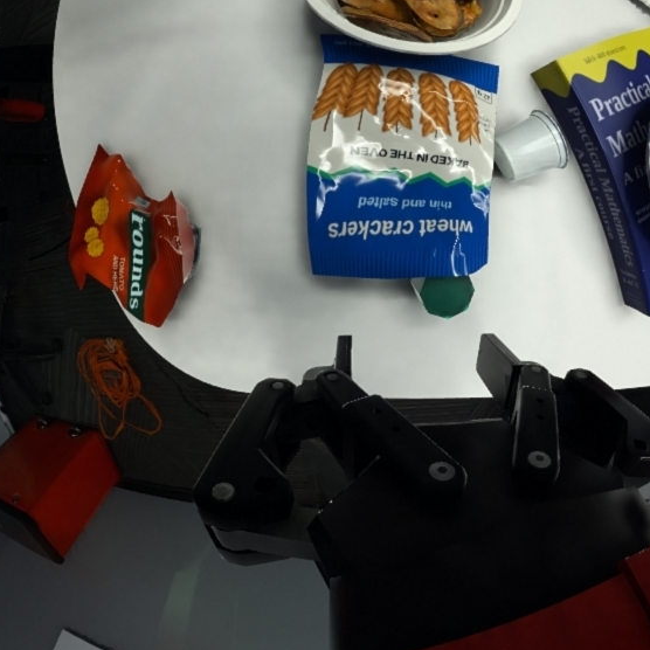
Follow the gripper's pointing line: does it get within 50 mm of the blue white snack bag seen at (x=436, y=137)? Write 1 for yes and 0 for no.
0
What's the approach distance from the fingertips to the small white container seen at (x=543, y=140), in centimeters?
About 6.8 cm, forward only.
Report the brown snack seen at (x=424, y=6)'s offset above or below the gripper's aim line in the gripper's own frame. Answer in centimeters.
The up/down offset of the brown snack seen at (x=424, y=6) from the tool axis, in the gripper's frame, is 21.7 cm up.
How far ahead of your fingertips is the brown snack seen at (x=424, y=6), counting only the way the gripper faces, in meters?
0.077 m or so.
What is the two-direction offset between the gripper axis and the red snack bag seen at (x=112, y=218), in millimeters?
It's 223 mm to the left and 72 mm up.
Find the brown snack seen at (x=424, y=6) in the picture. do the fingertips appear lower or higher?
The fingertips are lower in the picture.
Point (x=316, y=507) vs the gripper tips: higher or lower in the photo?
In the photo, point (x=316, y=507) appears lower than the gripper tips.
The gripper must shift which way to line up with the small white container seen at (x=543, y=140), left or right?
Pretty sure it's right.
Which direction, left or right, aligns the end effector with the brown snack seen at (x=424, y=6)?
Right, as far as I can tell.
